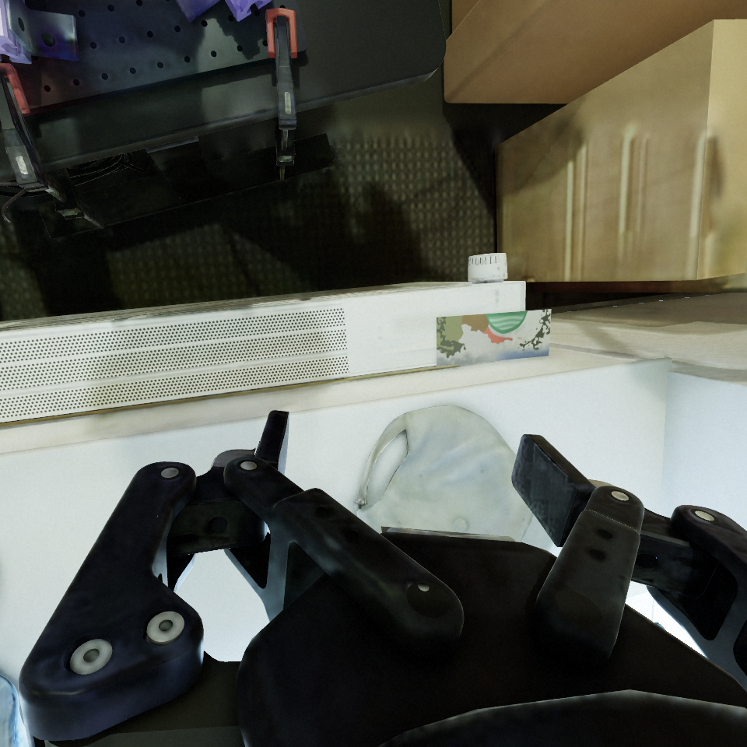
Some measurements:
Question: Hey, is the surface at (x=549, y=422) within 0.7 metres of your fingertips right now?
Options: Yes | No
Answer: Yes

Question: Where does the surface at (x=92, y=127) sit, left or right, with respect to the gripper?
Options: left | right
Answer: left

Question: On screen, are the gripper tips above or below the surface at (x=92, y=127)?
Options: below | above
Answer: below

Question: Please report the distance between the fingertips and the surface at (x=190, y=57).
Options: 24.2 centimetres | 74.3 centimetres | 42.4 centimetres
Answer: 42.4 centimetres

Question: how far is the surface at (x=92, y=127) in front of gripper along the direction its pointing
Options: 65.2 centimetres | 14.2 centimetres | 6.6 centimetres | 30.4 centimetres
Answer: 30.4 centimetres

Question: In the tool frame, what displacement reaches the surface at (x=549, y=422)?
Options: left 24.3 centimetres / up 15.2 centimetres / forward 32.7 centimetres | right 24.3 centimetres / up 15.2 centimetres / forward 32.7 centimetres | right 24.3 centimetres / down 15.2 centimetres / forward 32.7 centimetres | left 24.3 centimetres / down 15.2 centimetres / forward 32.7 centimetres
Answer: right 24.3 centimetres / down 15.2 centimetres / forward 32.7 centimetres

